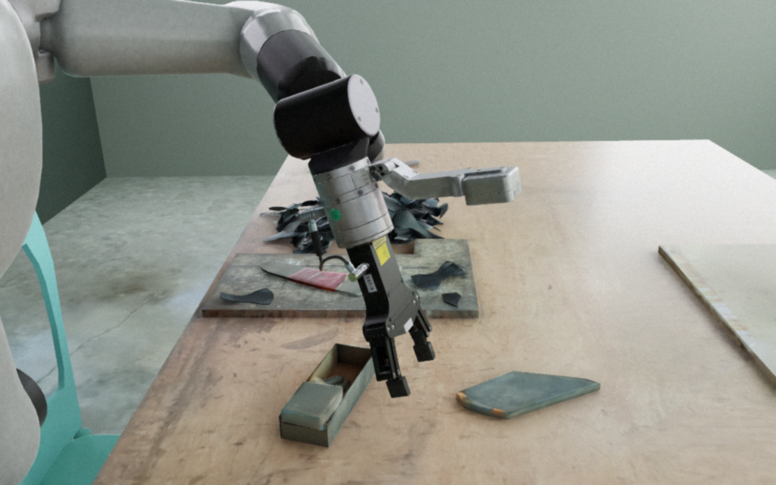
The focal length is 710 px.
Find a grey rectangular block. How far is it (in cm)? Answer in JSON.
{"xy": [302, 403], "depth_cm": 81.0}
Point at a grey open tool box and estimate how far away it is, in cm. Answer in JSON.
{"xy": [355, 368], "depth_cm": 94.6}
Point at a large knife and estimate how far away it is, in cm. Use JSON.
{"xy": [333, 286], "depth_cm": 114.3}
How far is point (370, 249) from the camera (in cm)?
66.1
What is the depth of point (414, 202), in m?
1.412
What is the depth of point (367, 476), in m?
0.753
